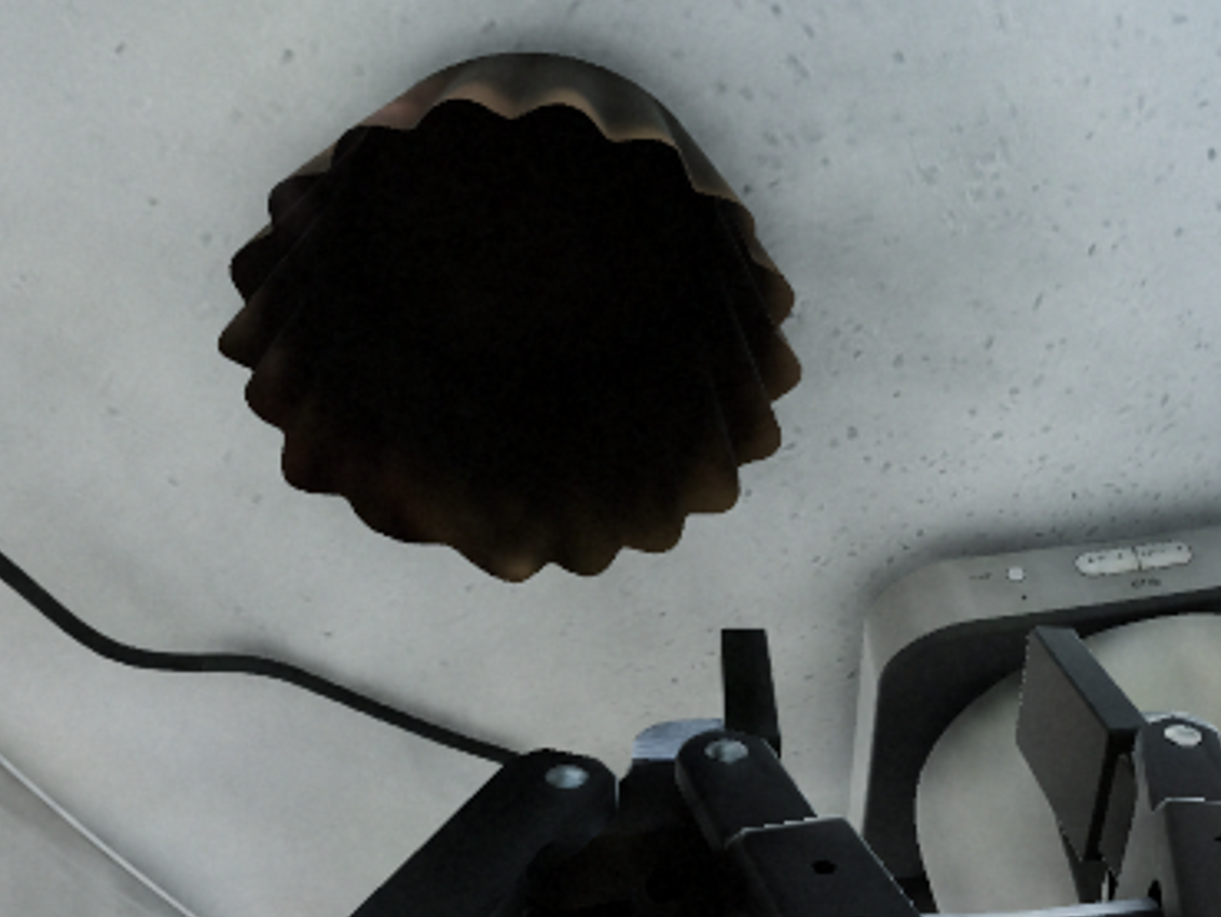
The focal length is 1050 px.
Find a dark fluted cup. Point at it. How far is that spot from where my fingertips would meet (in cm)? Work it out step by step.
Where the fingertips would meet: pixel (894, 680), depth ≈ 16.6 cm
Dark fluted cup: pixel (554, 392), depth ≈ 28.0 cm
Forward = object depth - fingertip depth = 28.0 - 16.6 = 11.4 cm
Right of the fingertips ≈ -6.9 cm
Down from the fingertips ≈ -5.6 cm
Distance = √(forward² + right² + down²) = √(11.4² + (-6.9)² + (-5.6)²) = 14.5 cm
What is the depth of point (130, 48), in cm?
21.1
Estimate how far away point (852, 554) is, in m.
0.34
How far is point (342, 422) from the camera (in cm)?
24.2
